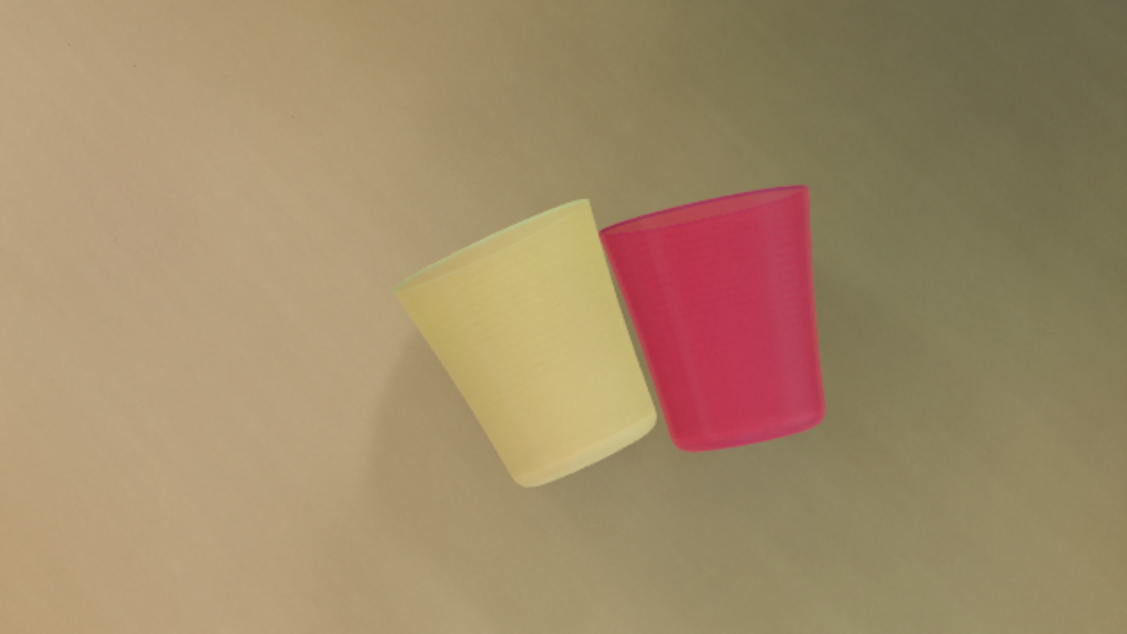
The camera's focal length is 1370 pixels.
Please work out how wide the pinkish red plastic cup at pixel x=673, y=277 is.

Roughly 6 cm.

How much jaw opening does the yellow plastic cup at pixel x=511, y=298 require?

Roughly 6 cm.

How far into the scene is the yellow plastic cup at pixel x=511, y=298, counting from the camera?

Roughly 44 cm.

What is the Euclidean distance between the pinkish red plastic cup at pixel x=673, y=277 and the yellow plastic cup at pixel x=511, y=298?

Roughly 5 cm.

